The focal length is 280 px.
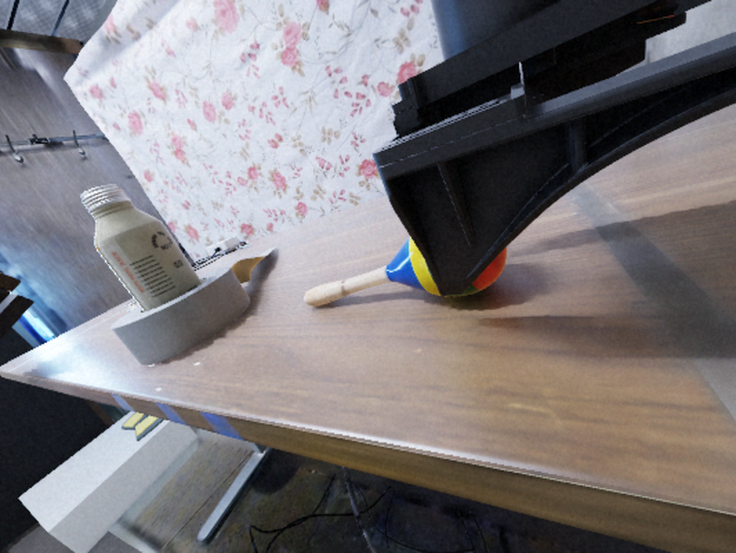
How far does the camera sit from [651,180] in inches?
9.32

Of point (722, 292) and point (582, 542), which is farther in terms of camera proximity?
point (582, 542)

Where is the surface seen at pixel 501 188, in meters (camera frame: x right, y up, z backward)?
(0.052, 0.034, -0.109)

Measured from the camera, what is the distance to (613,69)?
13.8 centimetres

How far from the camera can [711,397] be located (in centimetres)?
8.6

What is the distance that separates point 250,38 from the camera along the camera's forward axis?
30.73 inches

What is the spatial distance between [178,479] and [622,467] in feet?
5.982

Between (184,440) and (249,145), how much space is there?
1.554 m

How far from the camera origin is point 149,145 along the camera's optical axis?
1.109 metres

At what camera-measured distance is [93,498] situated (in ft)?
3.907

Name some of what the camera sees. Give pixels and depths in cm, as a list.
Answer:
- large white box [140, 452]: 134.1 cm
- gray duct tape [144, 339]: 27.7 cm
- colorful striped maraca [414, 267]: 17.5 cm

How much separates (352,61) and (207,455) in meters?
1.770

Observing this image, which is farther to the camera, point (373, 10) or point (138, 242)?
point (373, 10)

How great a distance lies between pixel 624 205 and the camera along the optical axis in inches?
8.46

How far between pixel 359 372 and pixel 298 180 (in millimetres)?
902

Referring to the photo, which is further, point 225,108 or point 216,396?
point 225,108

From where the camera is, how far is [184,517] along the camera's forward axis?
1127mm

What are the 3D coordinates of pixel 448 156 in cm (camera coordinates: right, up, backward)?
(2.7, 4.0, -9.3)
